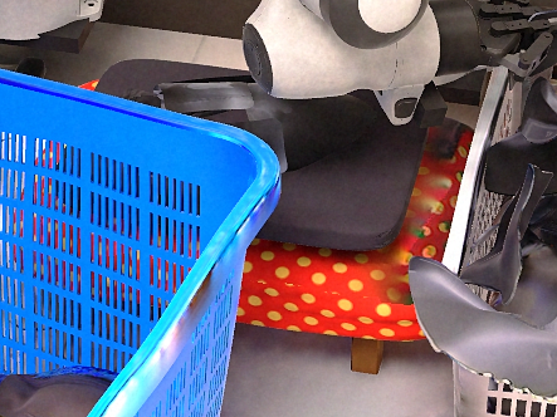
the depth at the spot at pixel 313,231?
223 centimeters.

Estimate the camera's range to the spot at pixel 555,362.
196 centimeters.

depth from camera for the spot at pixel 215,111
237 centimeters.

how far away is the spot at pixel 103,114 from the camera in this shot
211 centimeters.

What's the spatial distance between the spot at pixel 179,239 and the spot at pixel 215,111?
27 centimeters.

What's the depth to the spot at pixel 468,416?
216 centimeters.

Give the depth of the spot at pixel 179,239 relative to the camera.
214 centimeters.

